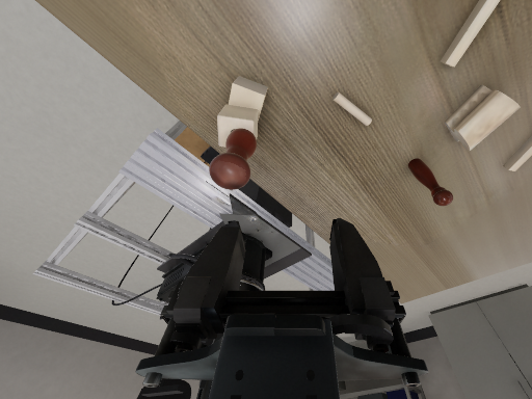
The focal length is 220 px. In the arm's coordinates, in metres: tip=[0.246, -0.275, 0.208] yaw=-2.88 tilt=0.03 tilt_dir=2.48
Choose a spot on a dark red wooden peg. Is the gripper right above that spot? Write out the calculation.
Dark red wooden peg: pixel (230, 162)
Where the gripper would land: (290, 130)
Error right in the picture ≈ -0.037 m
Error up in the picture ≈ 0.028 m (measured parallel to the ground, though from here the point appears below the landing spot)
Picture right, in the arm's axes = (cos(yaw), sin(yaw)) = (cos(-2.88), sin(-2.88)) = (-0.966, -0.259)
Picture up, in the arm's axes = (-sin(yaw), cos(yaw)) = (0.259, -0.966)
Move = error right · picture right + error up · picture up = -0.037 · (-0.966, -0.259) + 0.028 · (0.259, -0.966) = (0.043, -0.017) m
Goal = tip + move = (0.246, -0.275) + (0.043, -0.017) = (0.289, -0.292) m
Distance to move = √(0.043² + (-0.017)²) = 0.046 m
Lined up (within 0.02 m)? 0.046 ≥ 0.02, so no
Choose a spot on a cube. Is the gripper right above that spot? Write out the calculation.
Cube: pixel (248, 117)
Where the gripper would land: (290, 130)
Error right in the picture ≈ -0.033 m
Error up in the picture ≈ 0.036 m
Picture right, in the arm's axes = (cos(yaw), sin(yaw)) = (cos(-2.88), sin(-2.88)) = (-0.966, -0.259)
Picture up, in the arm's axes = (-sin(yaw), cos(yaw)) = (0.259, -0.966)
Move = error right · picture right + error up · picture up = -0.033 · (-0.966, -0.259) + 0.036 · (0.259, -0.966) = (0.041, -0.026) m
Goal = tip + move = (0.246, -0.275) + (0.041, -0.026) = (0.287, -0.301) m
Distance to move = √(0.041² + (-0.026)²) = 0.049 m
Lined up (within 0.02 m)? 0.049 ≥ 0.02, so no
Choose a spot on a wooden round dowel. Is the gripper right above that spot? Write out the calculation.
Wooden round dowel: pixel (339, 98)
Where the gripper would land: (290, 130)
Error right in the picture ≈ 0.049 m
Error up in the picture ≈ 0.038 m
Picture right, in the arm's axes = (cos(yaw), sin(yaw)) = (cos(-2.88), sin(-2.88)) = (-0.966, -0.259)
Picture up, in the arm's axes = (-sin(yaw), cos(yaw)) = (0.259, -0.966)
Move = error right · picture right + error up · picture up = 0.049 · (-0.966, -0.259) + 0.038 · (0.259, -0.966) = (-0.037, -0.049) m
Goal = tip + move = (0.246, -0.275) + (-0.037, -0.049) = (0.209, -0.324) m
Distance to move = √((-0.037)² + (-0.049)²) = 0.061 m
Lined up (within 0.02 m)? 0.061 ≥ 0.02, so no
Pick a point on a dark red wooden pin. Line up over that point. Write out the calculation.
Dark red wooden pin: pixel (418, 166)
Where the gripper would land: (290, 130)
Error right in the picture ≈ 0.151 m
Error up in the picture ≈ -0.039 m
Picture right, in the arm's axes = (cos(yaw), sin(yaw)) = (cos(-2.88), sin(-2.88)) = (-0.966, -0.259)
Picture up, in the arm's axes = (-sin(yaw), cos(yaw)) = (0.259, -0.966)
Move = error right · picture right + error up · picture up = 0.151 · (-0.966, -0.259) + (-0.039) · (0.259, -0.966) = (-0.156, -0.001) m
Goal = tip + move = (0.246, -0.275) + (-0.156, -0.001) = (0.090, -0.276) m
Distance to move = √((-0.156)² + (-0.001)²) = 0.156 m
Lined up before the move (within 0.02 m)? 0.156 ≥ 0.02, so no
